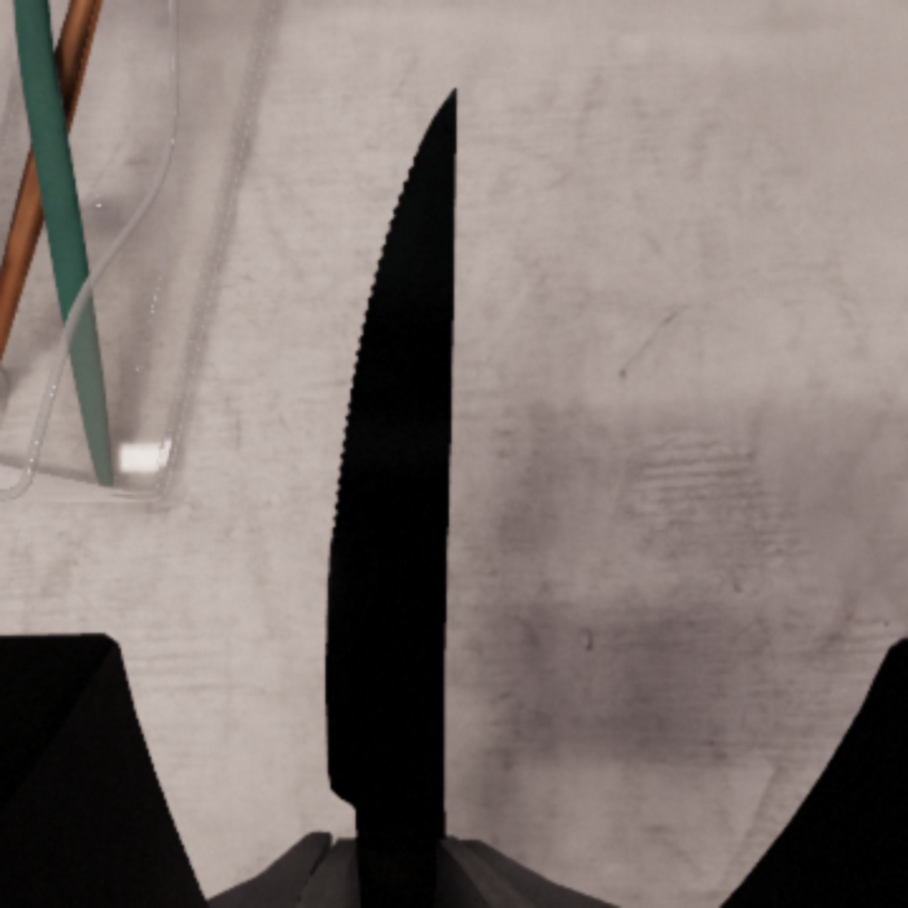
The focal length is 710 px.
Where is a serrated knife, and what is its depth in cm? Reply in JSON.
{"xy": [387, 614], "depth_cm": 11.2}
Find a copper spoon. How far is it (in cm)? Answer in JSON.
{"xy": [21, 238], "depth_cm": 17.6}
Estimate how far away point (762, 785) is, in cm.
17.3
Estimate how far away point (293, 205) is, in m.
0.197
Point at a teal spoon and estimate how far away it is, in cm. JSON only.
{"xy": [44, 94], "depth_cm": 15.8}
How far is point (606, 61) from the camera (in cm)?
19.2
